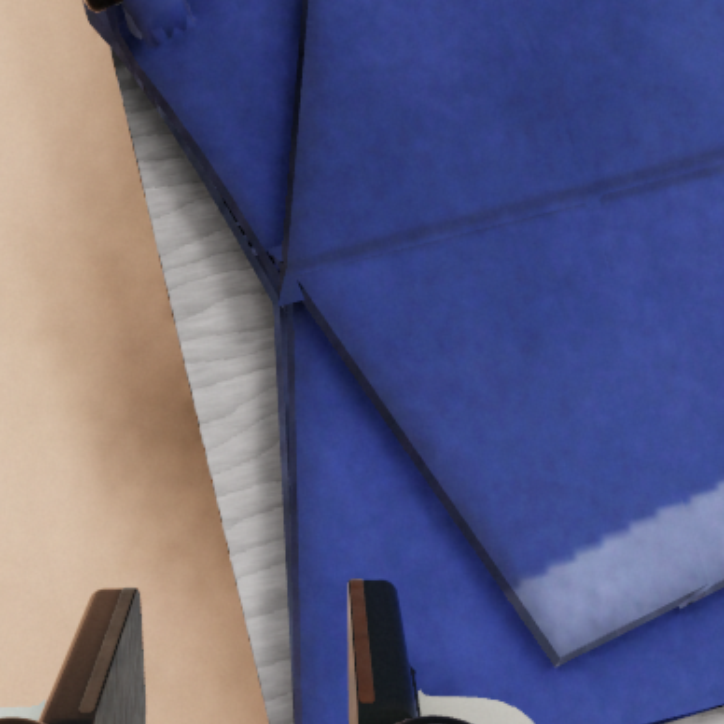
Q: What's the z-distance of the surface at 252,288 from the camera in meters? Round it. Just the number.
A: 0.22
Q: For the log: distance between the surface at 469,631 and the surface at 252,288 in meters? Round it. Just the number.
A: 0.07
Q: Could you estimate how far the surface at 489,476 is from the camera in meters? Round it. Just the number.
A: 0.20
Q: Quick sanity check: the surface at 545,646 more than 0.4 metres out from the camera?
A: No
